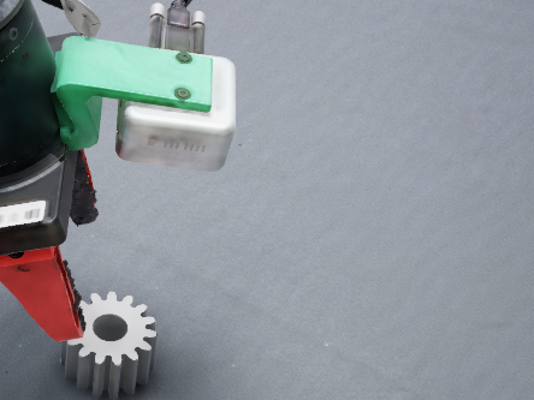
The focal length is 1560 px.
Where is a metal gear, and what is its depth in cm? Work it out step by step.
Pixel: (105, 362)
Opposite edges: (103, 390), (115, 292)
Apparent span = √((115 − 103)² + (390 − 292)²) = 99 px
Physical span ≈ 4.4 cm
Distance from the camera = focal length × physical span ÷ apparent span = 1560 × 4.4 ÷ 99 = 69.3 cm
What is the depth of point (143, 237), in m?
0.767
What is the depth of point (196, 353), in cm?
71.9
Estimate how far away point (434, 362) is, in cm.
72.6
